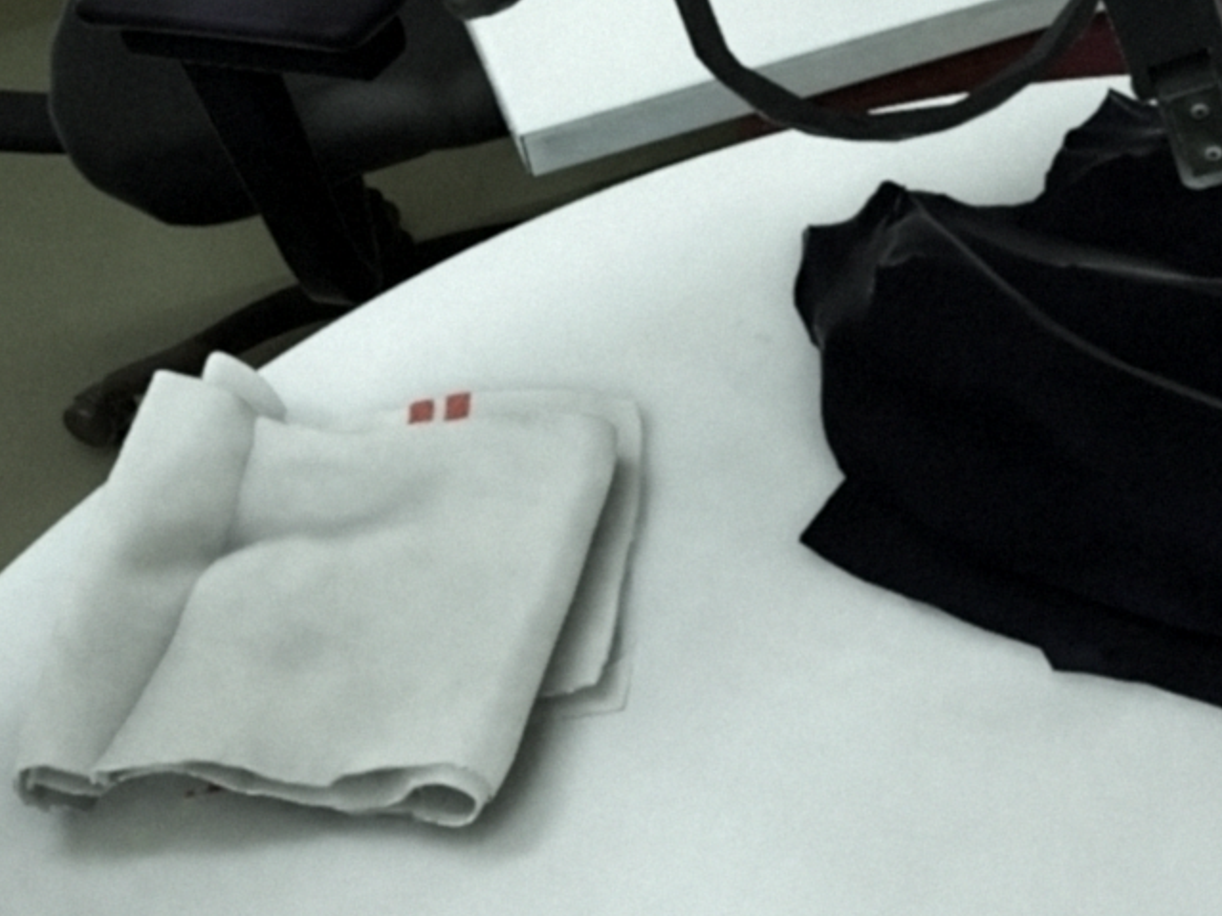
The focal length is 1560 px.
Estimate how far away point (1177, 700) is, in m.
0.457
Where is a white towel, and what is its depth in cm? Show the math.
Location: (383, 536)
Endpoints: (68, 579), (617, 605)
Size in the image = √((617 − 68)² + (605 − 579)²) = 550 px
Physical size ≈ 17.0 cm
Distance from the camera = focal length × physical size / size in the image = 1560 × 17.0 / 550 = 48.2 cm
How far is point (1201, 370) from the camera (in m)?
0.501
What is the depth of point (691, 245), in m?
0.648
